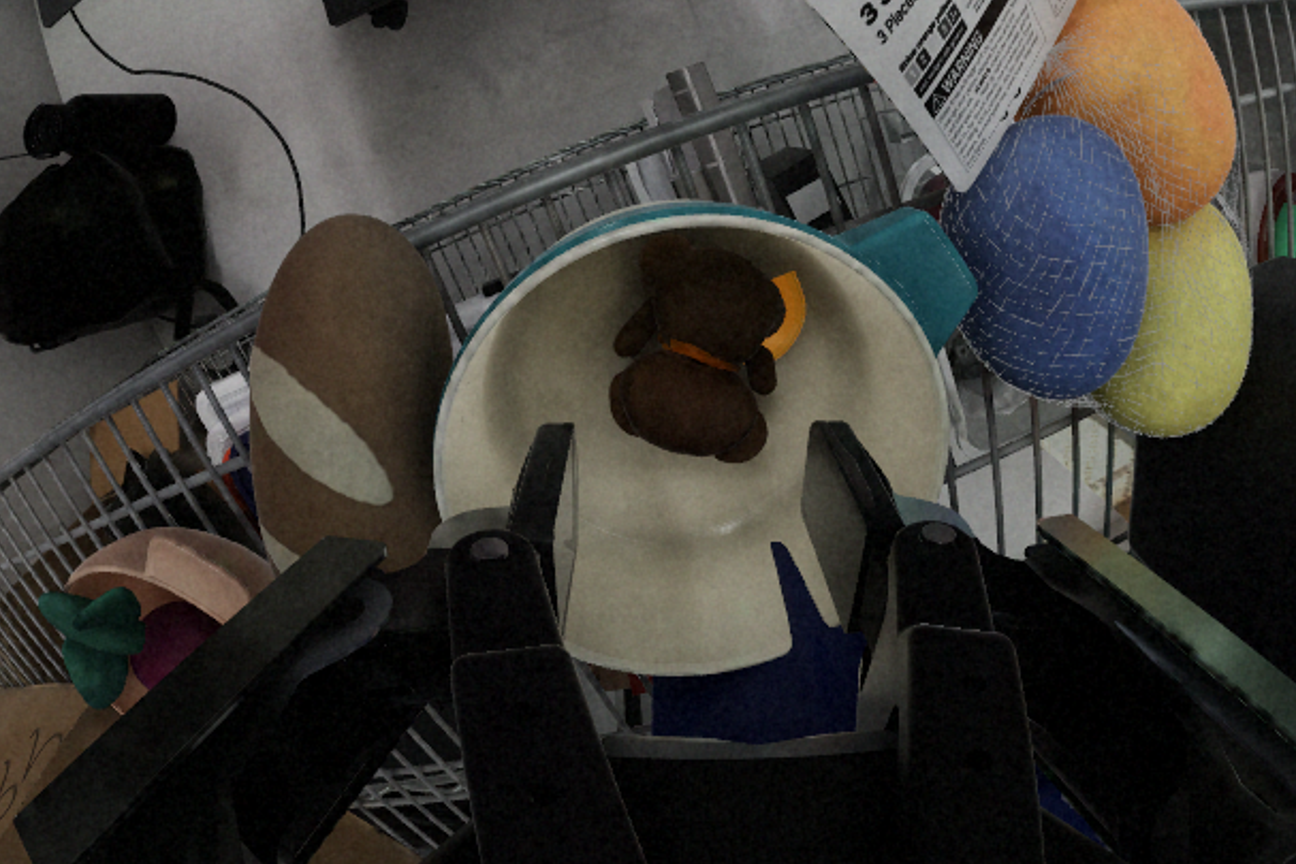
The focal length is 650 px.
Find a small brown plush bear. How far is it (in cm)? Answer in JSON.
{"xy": [724, 295], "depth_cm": 15.9}
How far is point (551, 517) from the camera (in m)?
0.090
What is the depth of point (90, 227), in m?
0.617
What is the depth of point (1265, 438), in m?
0.138
